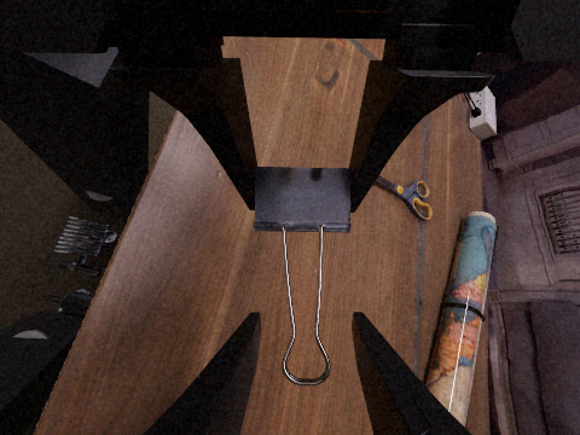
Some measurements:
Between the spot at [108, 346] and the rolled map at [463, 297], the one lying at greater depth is the rolled map at [463, 297].
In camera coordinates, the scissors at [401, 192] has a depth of 44 centimetres.
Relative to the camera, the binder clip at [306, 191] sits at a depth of 13 centimetres.
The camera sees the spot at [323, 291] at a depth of 34 centimetres.
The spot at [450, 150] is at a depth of 59 centimetres.
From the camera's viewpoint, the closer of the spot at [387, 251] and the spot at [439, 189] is the spot at [387, 251].
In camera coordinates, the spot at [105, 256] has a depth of 94 centimetres.
